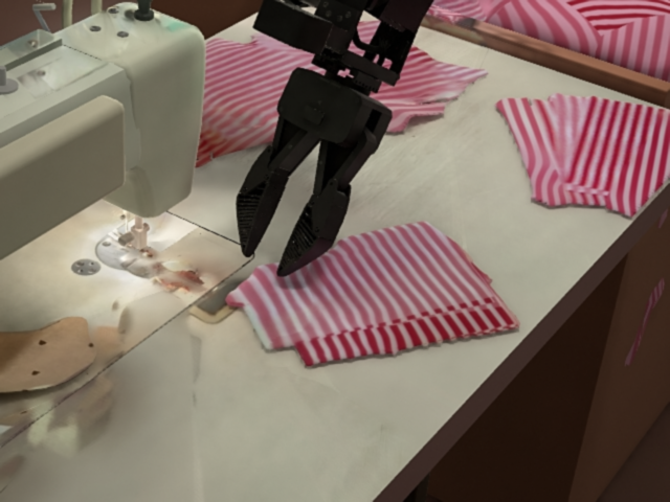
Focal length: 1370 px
<question>How far away from the viewer does the spot at (430, 132) sit? Give it in m. Format: JSON</question>
<answer>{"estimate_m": 1.45}</answer>
<question>Where along the depth axis is the spot at (362, 66), counting from the camera? Give it in m. Format: JSON</question>
<answer>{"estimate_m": 1.15}</answer>
<question>Camera distance of the spot at (178, 324)? Give it in m. Format: JSON</question>
<answer>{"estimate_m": 1.14}</answer>
<question>Work out whether the spot at (176, 311) or the spot at (632, 498) is the more distant one. Format: JSON</question>
<answer>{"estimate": "spot at (632, 498)"}</answer>
<question>What's the z-distance of the spot at (141, 257) from the camera? Give it in m. Format: JSON</question>
<answer>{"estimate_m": 1.22}</answer>
